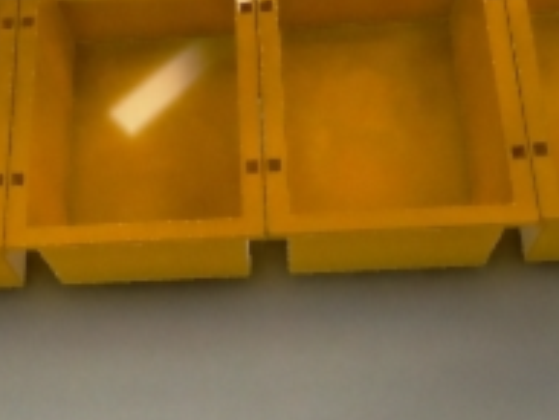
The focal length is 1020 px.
Q: what depth is the yellow container near 421,157 at
Answer in a sentence.
A: The yellow container near 421,157 lies at roughly 561 mm from the camera.
Q: Need depth of the spot at 146,308 from the camera. Answer in a sentence.
A: The distance from the camera to the spot at 146,308 is 531 mm.
Q: Between the yellow container near 421,157 and the spot at 415,366, what's the distance? Answer in a sentence.
A: Taking depth into account, the yellow container near 421,157 and the spot at 415,366 are 115 mm apart.
Q: Depth reading at the spot at 241,343? Tell me briefly.
A: The depth of the spot at 241,343 is 523 mm.
Q: Give me the depth of the spot at 102,166. Answer in a sentence.
A: The z-distance from the camera to the spot at 102,166 is 562 mm.
Q: depth of the spot at 464,172
Answer in a sentence.
A: Looking through the camera, the spot at 464,172 is about 557 mm away.
Q: Let me know the depth of the spot at 415,366. Answer in a sentence.
A: From where the picture was taken, the spot at 415,366 is about 518 mm away.
Q: What is the direct line distance between the spot at 102,166 and the spot at 320,389? Answer in a sentence.
A: The spot at 320,389 lies at a distance from the spot at 102,166 of about 171 mm.
